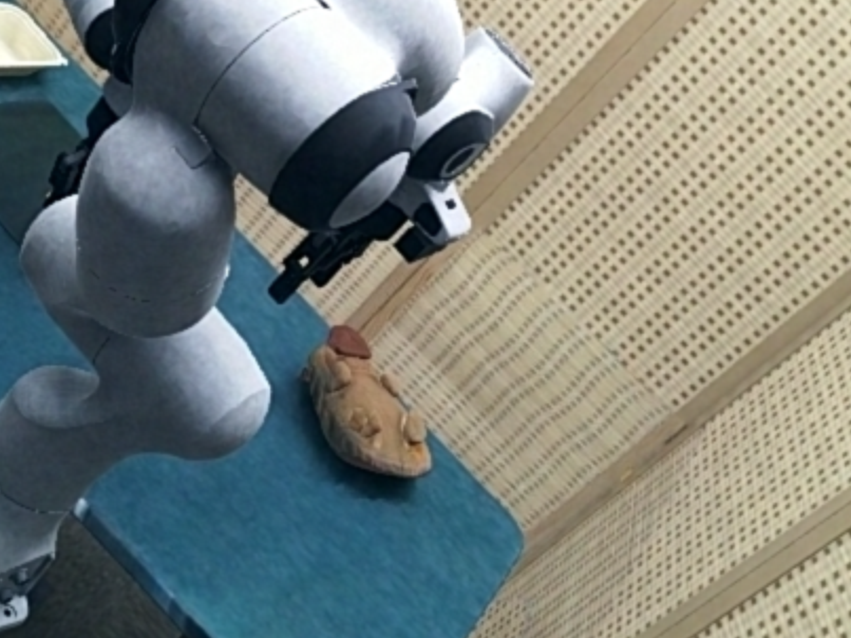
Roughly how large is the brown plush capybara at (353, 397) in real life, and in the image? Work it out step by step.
True size ≈ 21.8 cm
Endpoints: (319, 344), (404, 477)
Apparent size = √((404 − 319)² + (477 − 344)²) = 158 px
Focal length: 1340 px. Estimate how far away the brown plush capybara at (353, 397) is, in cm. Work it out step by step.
Depth = focal length × true size ÷ apparent size = 1340 × 21.8 ÷ 158 = 184.9 cm
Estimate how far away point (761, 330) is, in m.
2.084
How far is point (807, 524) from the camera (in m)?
1.673
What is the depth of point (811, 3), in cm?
191.5
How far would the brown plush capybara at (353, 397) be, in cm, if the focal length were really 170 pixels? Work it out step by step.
Depth = focal length × true size ÷ apparent size = 170 × 21.8 ÷ 158 = 23.5 cm
